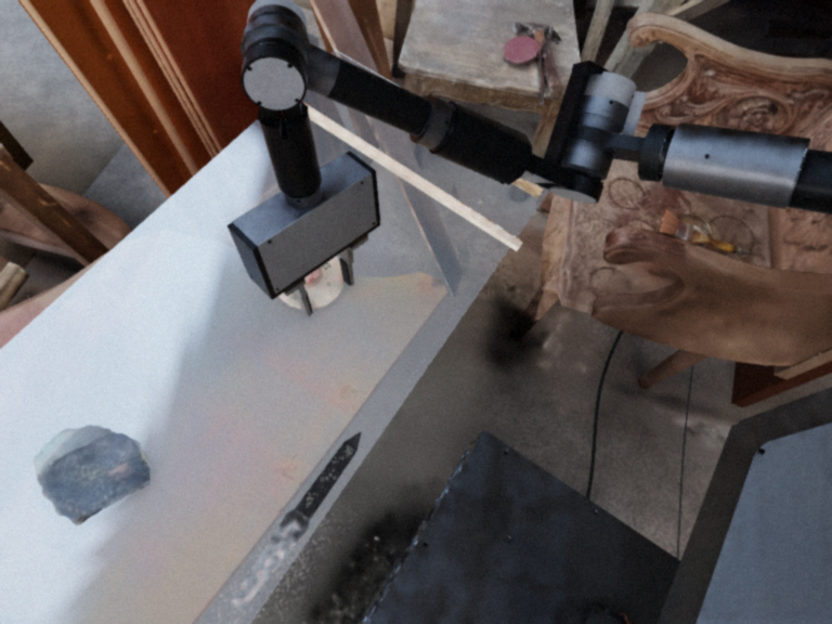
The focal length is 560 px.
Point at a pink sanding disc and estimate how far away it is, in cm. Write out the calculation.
Pixel: (520, 46)
Edge pixels: (504, 50), (538, 50)
Size in the image = 538 - 504 = 34 px
Actual size ≈ 8.7 cm
Distance from the camera = focal length × actual size / size in the image = 560 × 8.7 / 34 = 143.3 cm
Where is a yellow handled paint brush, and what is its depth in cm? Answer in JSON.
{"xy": [672, 230], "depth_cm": 125.0}
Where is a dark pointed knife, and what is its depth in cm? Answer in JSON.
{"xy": [291, 533], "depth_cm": 58.3}
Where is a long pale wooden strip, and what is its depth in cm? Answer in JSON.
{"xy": [324, 122], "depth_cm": 80.8}
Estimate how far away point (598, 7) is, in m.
1.65
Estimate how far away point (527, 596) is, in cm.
103.2
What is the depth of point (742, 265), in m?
0.99
